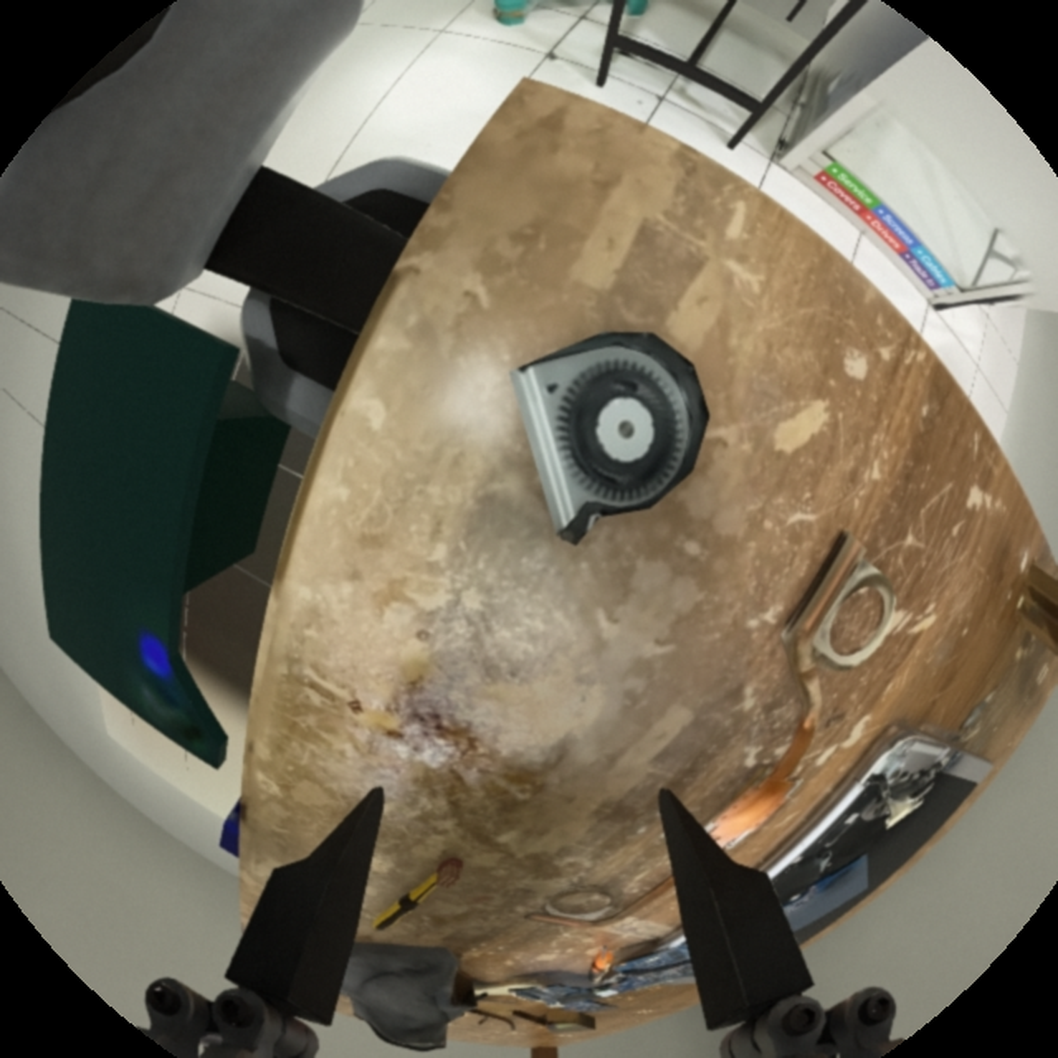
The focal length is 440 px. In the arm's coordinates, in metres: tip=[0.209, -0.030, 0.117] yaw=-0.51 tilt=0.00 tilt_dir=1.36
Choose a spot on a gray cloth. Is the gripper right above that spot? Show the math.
Gray cloth: pixel (394, 1002)
Where the gripper would land: (523, 667)
Gap right in the image: about -0.110 m
Gap up in the image: about -0.341 m
Image right, in the arm's axes = (cos(yaw), sin(yaw)) = (cos(-0.51), sin(-0.51)) = (0.873, -0.488)
Image up, in the arm's axes = (-sin(yaw), cos(yaw)) = (0.488, 0.873)
Move = gap right * image right + gap up * image up = -0.110 * (0.873, -0.488) + (-0.341) * (0.488, 0.873) = (-0.262, -0.244) m
Target = tip + move = (0.209, -0.030) + (-0.262, -0.244) = (-0.053, -0.274) m
Length of the move = sqrt((-0.262)^2 + (-0.244)^2) = 0.358 m
Lined up (within 0.02 m)? 0.358 >= 0.02, so no
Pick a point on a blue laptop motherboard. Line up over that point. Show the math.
Blue laptop motherboard: pixel (678, 961)
Where the gripper would land: (523, 667)
Gap right in the image: about 0.119 m
Gap up in the image: about -0.298 m
Image right, in the arm's axes = (cos(yaw), sin(yaw)) = (cos(-0.51), sin(-0.51)) = (0.873, -0.488)
Image up, in the arm's axes = (-sin(yaw), cos(yaw)) = (0.488, 0.873)
Move = gap right * image right + gap up * image up = 0.119 * (0.873, -0.488) + (-0.298) * (0.488, 0.873) = (-0.042, -0.318) m
Target = tip + move = (0.209, -0.030) + (-0.042, -0.318) = (0.167, -0.348) m
Length of the move = sqrt((-0.042)^2 + (-0.318)^2) = 0.321 m
Lined up before the move (within 0.02 m)? 0.321 >= 0.02, so no
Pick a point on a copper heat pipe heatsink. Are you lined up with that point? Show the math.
Copper heat pipe heatsink: pixel (736, 825)
Where the gripper would land: (523, 667)
Gap right in the image: about 0.107 m
Gap up in the image: about -0.106 m
Image right, in the arm's axes = (cos(yaw), sin(yaw)) = (cos(-0.51), sin(-0.51)) = (0.873, -0.488)
Image up, in the arm's axes = (-sin(yaw), cos(yaw)) = (0.488, 0.873)
Move = gap right * image right + gap up * image up = 0.107 * (0.873, -0.488) + (-0.106) * (0.488, 0.873) = (0.042, -0.145) m
Target = tip + move = (0.209, -0.030) + (0.042, -0.145) = (0.251, -0.175) m
Length of the move = sqrt(0.042^2 + (-0.145)^2) = 0.151 m
Lined up (within 0.02 m)? 0.151 >= 0.02, so no
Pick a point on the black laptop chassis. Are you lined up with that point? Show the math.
Black laptop chassis: pixel (885, 837)
Where the gripper would land: (523, 667)
Gap right in the image: about 0.256 m
Gap up in the image: about -0.175 m
Image right, in the arm's axes = (cos(yaw), sin(yaw)) = (cos(-0.51), sin(-0.51)) = (0.873, -0.488)
Image up, in the arm's axes = (-sin(yaw), cos(yaw)) = (0.488, 0.873)
Move = gap right * image right + gap up * image up = 0.256 * (0.873, -0.488) + (-0.175) * (0.488, 0.873) = (0.138, -0.278) m
Target = tip + move = (0.209, -0.030) + (0.138, -0.278) = (0.347, -0.308) m
Length of the move = sqrt(0.138^2 + (-0.278)^2) = 0.310 m
Lined up (within 0.02 m)? 0.310 >= 0.02, so no
